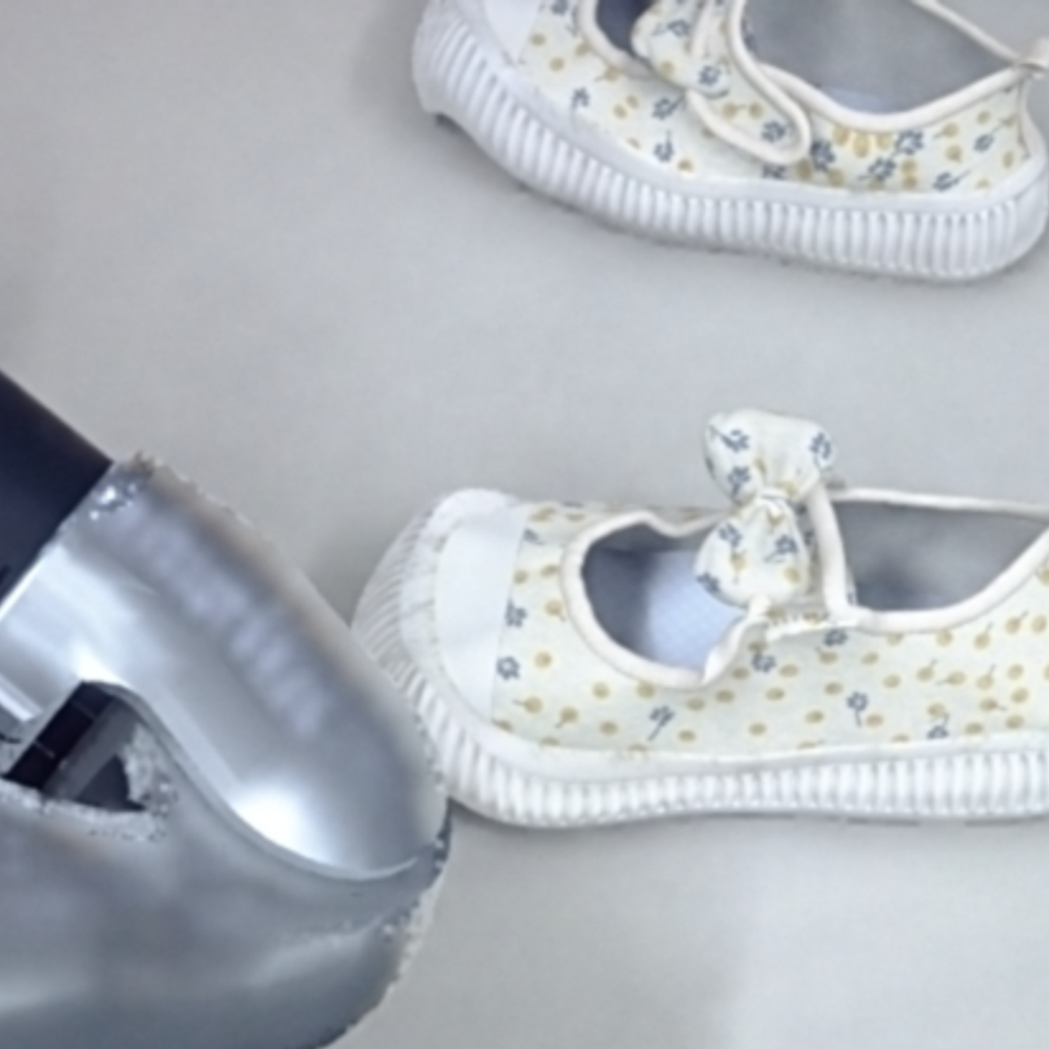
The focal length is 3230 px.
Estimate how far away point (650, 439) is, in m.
0.849
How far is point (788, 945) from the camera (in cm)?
74.8
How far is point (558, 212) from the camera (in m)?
0.904
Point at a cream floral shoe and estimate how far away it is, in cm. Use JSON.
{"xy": [864, 673], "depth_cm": 73.5}
